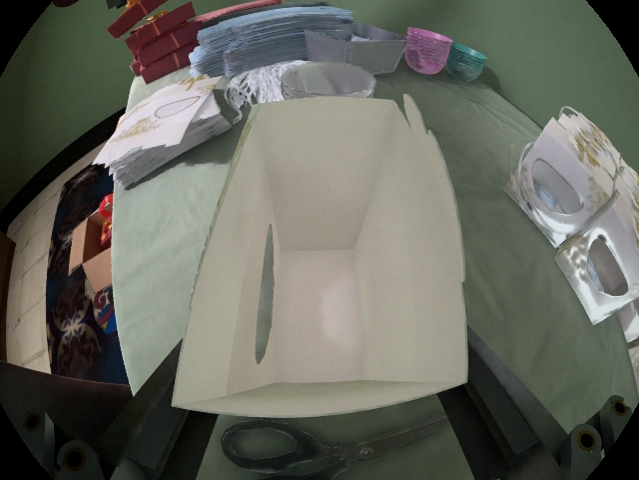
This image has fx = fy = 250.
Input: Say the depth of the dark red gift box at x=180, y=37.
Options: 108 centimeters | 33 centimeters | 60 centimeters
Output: 33 centimeters
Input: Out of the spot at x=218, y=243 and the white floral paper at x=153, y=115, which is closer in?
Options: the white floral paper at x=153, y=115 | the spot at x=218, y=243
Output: the spot at x=218, y=243
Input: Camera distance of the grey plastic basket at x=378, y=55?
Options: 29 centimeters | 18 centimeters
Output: 29 centimeters
